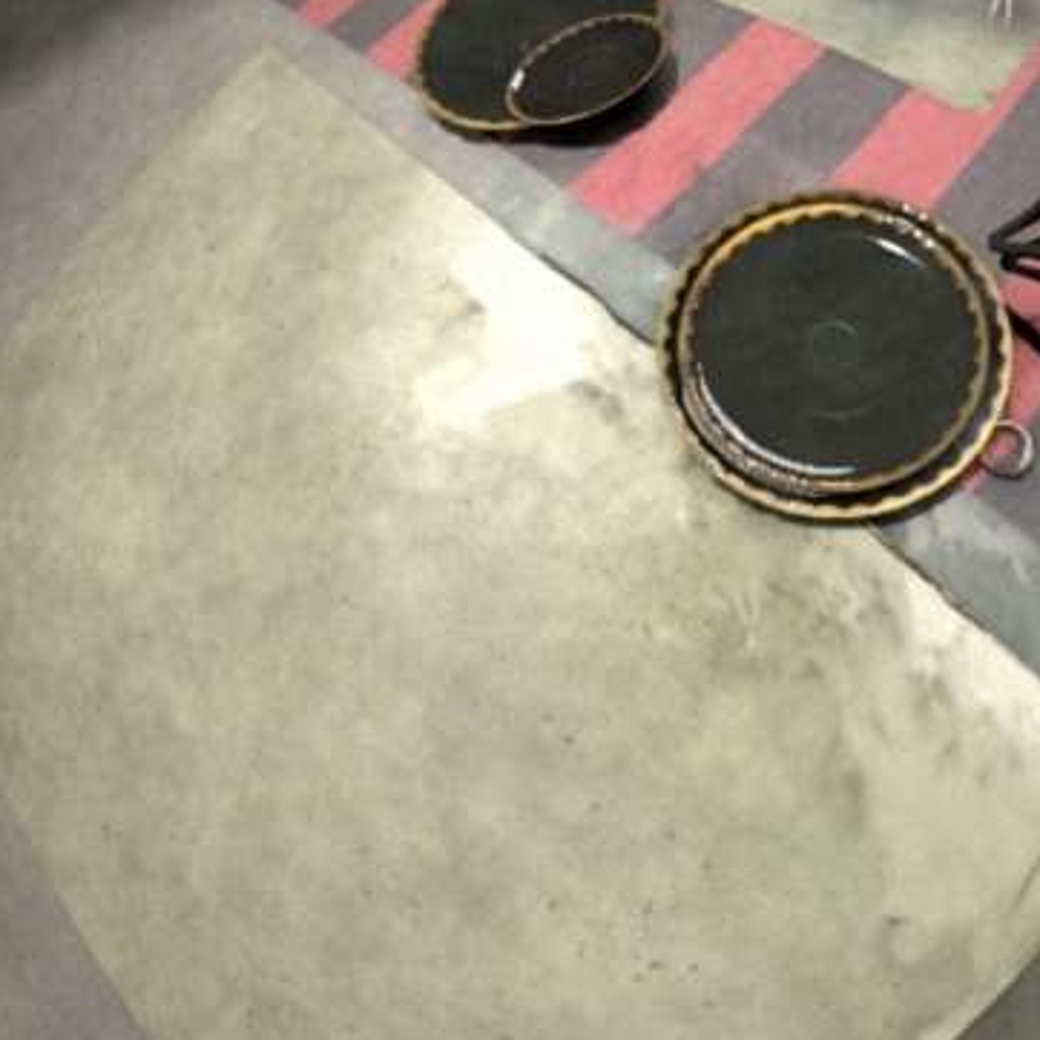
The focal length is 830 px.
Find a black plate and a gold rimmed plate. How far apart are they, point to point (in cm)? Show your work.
Black plate: pixel (699, 440), depth ≈ 77.4 cm
Gold rimmed plate: pixel (874, 369), depth ≈ 77.5 cm
Offset across the image ≈ 18.3 cm
Depth offset = 77.5 - 77.4 = 0.1 cm
Distance = √(offset across the image² + depth offset²) = √(18.3² + 0.1²) = 18.3 cm
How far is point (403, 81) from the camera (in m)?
1.06
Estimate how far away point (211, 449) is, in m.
0.92
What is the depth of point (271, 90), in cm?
112.6
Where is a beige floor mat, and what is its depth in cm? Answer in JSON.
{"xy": [337, 466], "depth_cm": 87.6}
